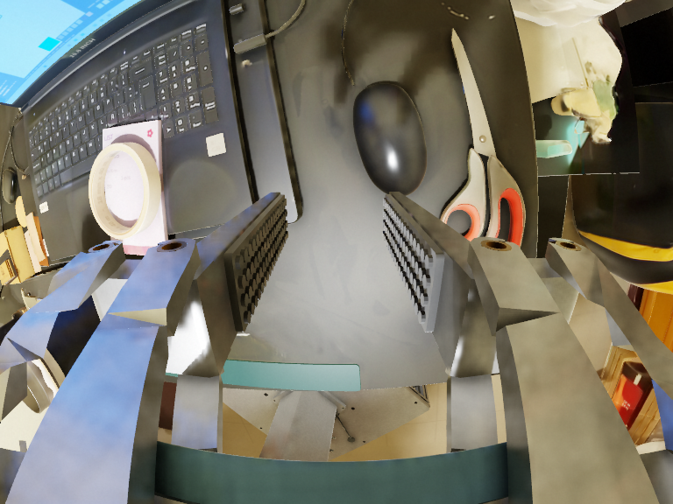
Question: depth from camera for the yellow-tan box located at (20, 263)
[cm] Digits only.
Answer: 35.3

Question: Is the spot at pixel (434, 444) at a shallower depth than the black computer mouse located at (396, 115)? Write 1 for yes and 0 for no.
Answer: 0

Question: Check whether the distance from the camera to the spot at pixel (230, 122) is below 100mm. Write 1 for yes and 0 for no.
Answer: 0

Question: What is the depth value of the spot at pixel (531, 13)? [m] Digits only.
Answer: 0.260

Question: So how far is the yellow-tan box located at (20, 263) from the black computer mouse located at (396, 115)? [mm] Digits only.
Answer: 632

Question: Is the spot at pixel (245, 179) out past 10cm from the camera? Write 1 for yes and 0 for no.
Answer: 1

